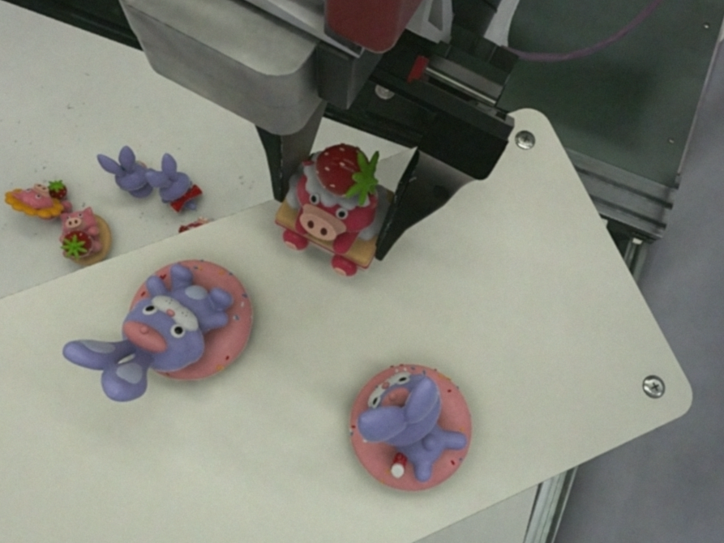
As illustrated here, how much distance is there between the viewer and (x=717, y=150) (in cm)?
66.1

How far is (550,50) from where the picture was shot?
0.769 metres

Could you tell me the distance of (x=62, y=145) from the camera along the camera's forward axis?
2.327ft

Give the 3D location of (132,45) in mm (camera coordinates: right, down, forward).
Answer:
(-302, -297, 765)

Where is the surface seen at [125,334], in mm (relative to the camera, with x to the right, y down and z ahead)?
(-105, 28, 256)

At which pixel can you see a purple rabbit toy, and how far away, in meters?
[174,322], 0.266 meters

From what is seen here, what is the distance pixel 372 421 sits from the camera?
228 mm

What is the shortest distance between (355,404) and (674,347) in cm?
41.6

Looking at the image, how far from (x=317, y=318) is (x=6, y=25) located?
699 millimetres

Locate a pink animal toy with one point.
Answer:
[49,203]

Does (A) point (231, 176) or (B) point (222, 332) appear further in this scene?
(A) point (231, 176)

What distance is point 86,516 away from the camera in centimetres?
28.8

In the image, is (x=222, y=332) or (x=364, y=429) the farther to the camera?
(x=222, y=332)

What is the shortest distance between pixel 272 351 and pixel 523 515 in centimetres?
44.3

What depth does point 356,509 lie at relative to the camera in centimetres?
29.4

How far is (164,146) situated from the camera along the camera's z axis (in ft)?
2.345

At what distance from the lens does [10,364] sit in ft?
1.000

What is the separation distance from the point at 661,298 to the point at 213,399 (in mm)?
536

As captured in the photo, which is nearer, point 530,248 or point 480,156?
point 480,156
